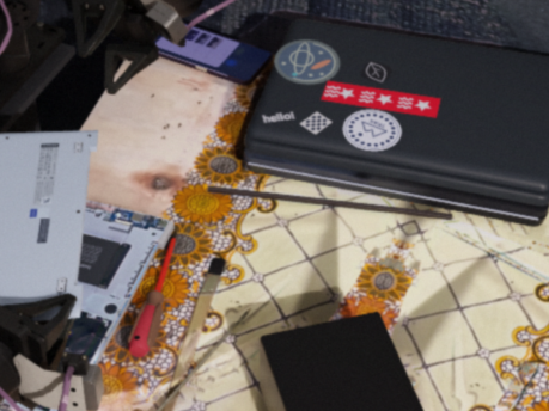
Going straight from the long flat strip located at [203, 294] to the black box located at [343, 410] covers 0.3 meters.
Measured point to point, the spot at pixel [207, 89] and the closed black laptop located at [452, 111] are 0.3 meters apart.
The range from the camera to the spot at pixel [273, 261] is 1.4 meters.
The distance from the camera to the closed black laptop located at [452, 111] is 1.5 meters.
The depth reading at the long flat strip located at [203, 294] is 1.4 meters.
